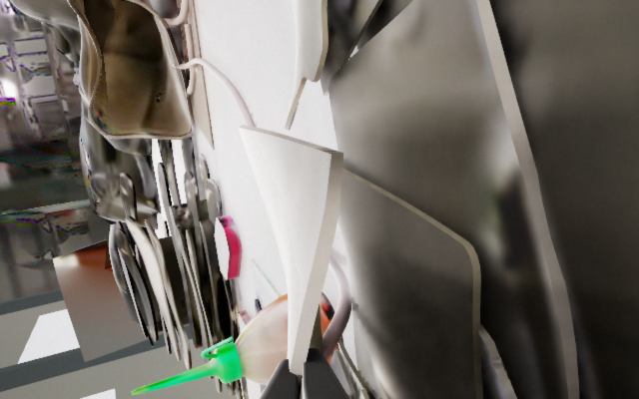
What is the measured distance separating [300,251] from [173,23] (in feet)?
2.310

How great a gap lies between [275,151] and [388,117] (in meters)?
0.074

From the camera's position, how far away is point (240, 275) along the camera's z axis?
768 mm

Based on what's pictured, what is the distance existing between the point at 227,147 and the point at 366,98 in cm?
48.3

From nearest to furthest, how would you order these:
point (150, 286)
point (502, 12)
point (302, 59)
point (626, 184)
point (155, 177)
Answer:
point (626, 184) → point (502, 12) → point (302, 59) → point (150, 286) → point (155, 177)

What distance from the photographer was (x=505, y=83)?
0.141 m

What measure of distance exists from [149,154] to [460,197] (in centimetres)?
153.7

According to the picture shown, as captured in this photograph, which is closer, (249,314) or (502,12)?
(502,12)

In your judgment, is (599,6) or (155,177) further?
(155,177)

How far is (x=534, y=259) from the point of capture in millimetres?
145

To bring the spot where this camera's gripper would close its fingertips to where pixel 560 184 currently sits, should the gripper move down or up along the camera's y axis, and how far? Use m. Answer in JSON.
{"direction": "up", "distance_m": 0.037}

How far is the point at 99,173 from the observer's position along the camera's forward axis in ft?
5.816

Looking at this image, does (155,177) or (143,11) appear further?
(155,177)

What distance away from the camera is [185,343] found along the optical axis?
0.878 metres

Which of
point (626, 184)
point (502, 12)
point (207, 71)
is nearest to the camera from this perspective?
point (626, 184)

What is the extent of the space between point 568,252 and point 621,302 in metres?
0.016

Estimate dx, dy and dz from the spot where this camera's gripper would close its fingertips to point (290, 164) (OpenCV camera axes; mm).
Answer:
(-2, -41, 10)

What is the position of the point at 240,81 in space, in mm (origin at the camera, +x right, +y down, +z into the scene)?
(-75, -112, 566)

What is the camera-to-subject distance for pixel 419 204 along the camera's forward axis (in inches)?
7.31

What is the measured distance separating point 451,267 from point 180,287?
2.878 feet

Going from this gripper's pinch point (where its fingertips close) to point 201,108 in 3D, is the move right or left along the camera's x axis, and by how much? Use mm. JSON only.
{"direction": "left", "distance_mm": 149}

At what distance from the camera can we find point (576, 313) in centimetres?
13.9

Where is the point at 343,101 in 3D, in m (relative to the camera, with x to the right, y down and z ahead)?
(0.010, -0.040, 0.242)

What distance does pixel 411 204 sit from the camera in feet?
0.626

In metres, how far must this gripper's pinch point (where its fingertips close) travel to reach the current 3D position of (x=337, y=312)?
0.143

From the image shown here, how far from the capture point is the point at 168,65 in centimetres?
97.9

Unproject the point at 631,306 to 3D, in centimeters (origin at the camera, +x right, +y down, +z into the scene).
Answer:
(6.4, 2.2, 12.3)
